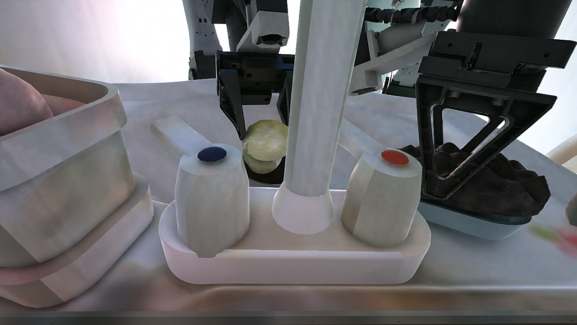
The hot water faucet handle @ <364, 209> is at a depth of 141 mm.
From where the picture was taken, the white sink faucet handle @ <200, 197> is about 123 mm away.
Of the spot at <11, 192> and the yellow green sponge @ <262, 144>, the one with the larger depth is the yellow green sponge @ <262, 144>.
